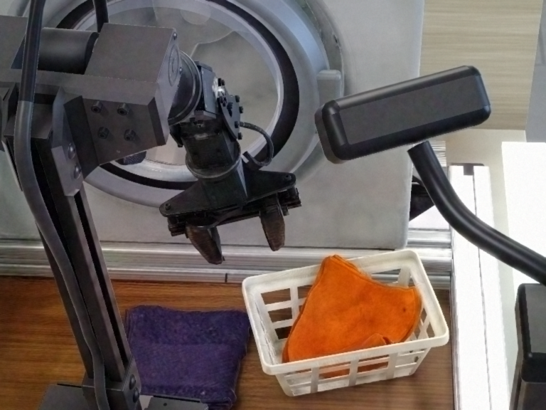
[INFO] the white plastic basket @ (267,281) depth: 103 cm
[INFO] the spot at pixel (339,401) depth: 101 cm
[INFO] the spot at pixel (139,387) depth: 72 cm
